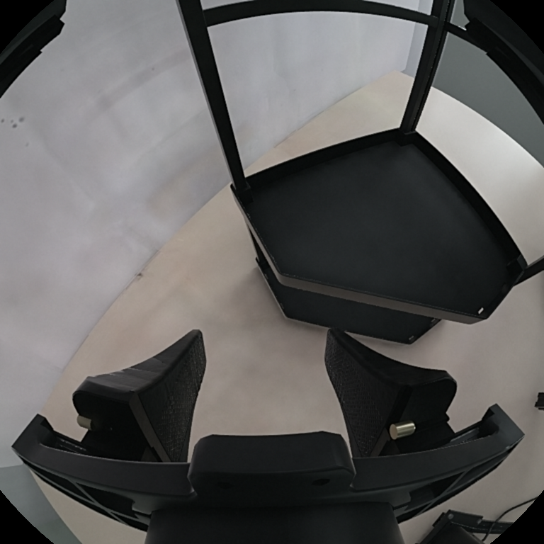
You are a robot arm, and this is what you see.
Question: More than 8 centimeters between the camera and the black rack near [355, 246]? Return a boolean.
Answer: True

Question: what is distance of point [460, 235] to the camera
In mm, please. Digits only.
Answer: 179

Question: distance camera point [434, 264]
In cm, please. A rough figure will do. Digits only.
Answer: 17

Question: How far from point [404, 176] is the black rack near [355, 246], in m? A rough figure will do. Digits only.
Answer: 0.11

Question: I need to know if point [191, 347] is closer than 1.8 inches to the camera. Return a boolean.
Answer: False

